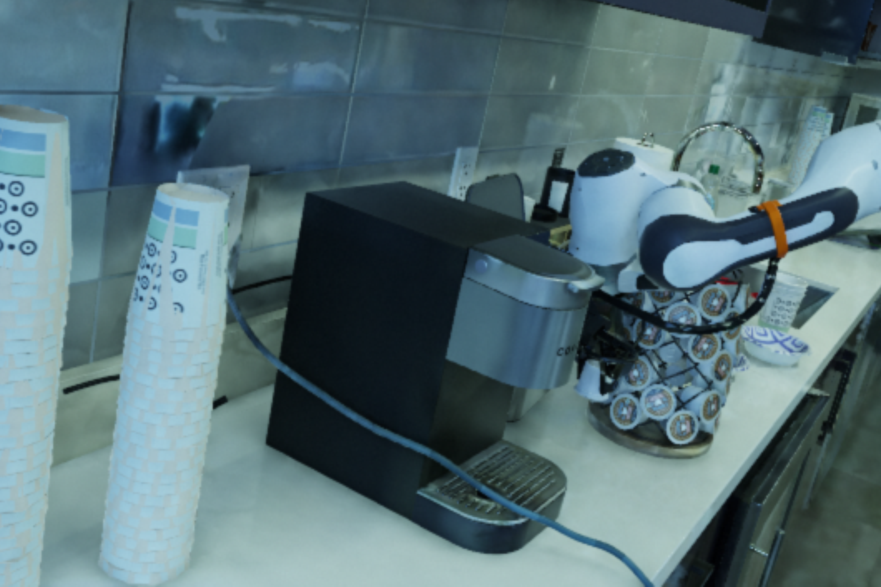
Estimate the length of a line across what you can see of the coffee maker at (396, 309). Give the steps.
Physical span ≈ 35.1 cm
Opposite edges: (292, 272), (571, 371)
Span in pixels = √((571 − 292)² + (371 − 272)²) = 296 px
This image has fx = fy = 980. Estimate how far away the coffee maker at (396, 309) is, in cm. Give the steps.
Distance from the camera = focal length × physical span / span in pixels = 980 × 35.1 / 296 = 116.2 cm
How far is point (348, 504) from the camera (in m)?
1.129
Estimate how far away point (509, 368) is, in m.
1.030
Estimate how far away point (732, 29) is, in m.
1.685
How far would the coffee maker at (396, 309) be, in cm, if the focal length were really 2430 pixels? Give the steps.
Distance from the camera = focal length × physical span / span in pixels = 2430 × 35.1 / 296 = 288.2 cm
